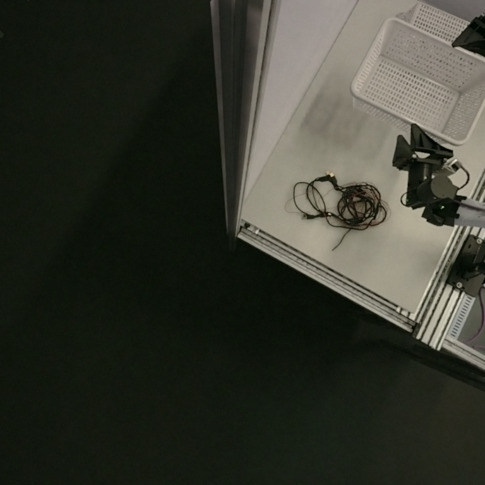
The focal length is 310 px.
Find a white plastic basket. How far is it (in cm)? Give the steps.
Position in the image: (460, 139)
Edge pixels: (363, 57), (481, 112)
Span in pixels = sqrt((481 - 363)^2 + (112 - 57)^2) = 130 px
Real span ≈ 35.8 cm
Depth = focal length * real span / span in pixels = 310 * 35.8 / 130 = 85.4 cm
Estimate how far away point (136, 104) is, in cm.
193.8
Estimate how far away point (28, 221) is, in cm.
182.9
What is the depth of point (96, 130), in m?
1.909
